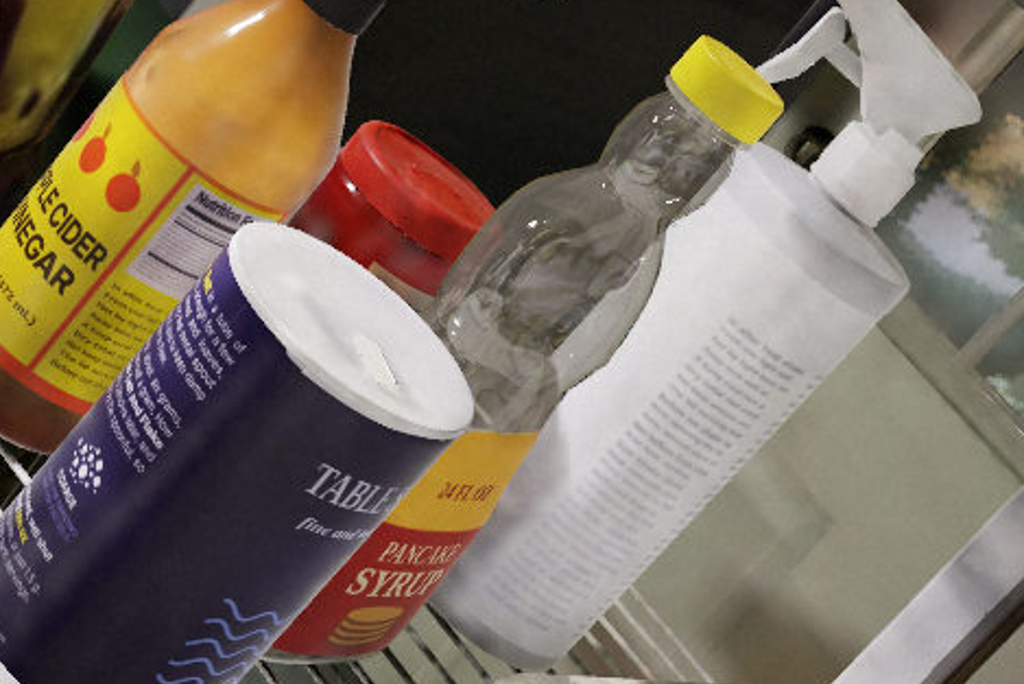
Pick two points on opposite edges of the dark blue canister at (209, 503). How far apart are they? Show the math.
Real size ≈ 8.2 cm
Edges: (96, 402), (314, 598)
Apparent size = sqrt((314 - 96)^2 + (598 - 402)^2) = 293 px
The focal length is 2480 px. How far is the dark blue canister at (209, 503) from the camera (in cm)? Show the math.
Distance from the camera = focal length * real size / apparent size = 2480 * 8.2 / 293 = 69.4 cm
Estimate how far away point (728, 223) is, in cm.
86.9
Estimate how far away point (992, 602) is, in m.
0.72
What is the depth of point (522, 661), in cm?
91.7
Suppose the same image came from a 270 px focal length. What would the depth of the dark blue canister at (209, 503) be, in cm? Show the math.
Distance from the camera = focal length * real size / apparent size = 270 * 8.2 / 293 = 7.6 cm
